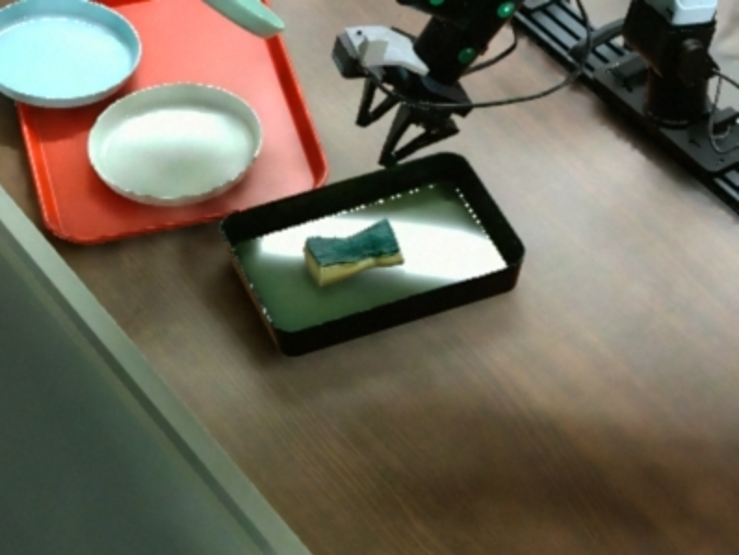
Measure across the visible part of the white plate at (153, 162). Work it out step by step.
True span ≈ 18.3 cm
Opposite edges: (89, 144), (261, 144)
Span in the image = 261 - 89 = 172 px
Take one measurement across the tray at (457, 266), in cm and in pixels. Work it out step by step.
True span ≈ 26.6 cm
Opposite edges: (247, 290), (503, 211)
Span in the image = sqrt((503 - 247)^2 + (290 - 211)^2) = 268 px
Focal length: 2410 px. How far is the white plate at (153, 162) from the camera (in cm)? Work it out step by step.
Distance from the camera = focal length * true span / span in the image = 2410 * 18.3 / 172 = 256.4 cm
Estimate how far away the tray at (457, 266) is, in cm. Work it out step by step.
Distance from the camera = focal length * true span / span in the image = 2410 * 26.6 / 268 = 239.2 cm
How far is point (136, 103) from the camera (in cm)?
259.4
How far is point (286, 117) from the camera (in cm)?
257.5
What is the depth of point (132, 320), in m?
2.393
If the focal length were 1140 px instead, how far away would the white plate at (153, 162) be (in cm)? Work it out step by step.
Distance from the camera = focal length * true span / span in the image = 1140 * 18.3 / 172 = 121.3 cm
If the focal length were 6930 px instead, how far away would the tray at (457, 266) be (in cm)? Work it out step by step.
Distance from the camera = focal length * true span / span in the image = 6930 * 26.6 / 268 = 687.8 cm
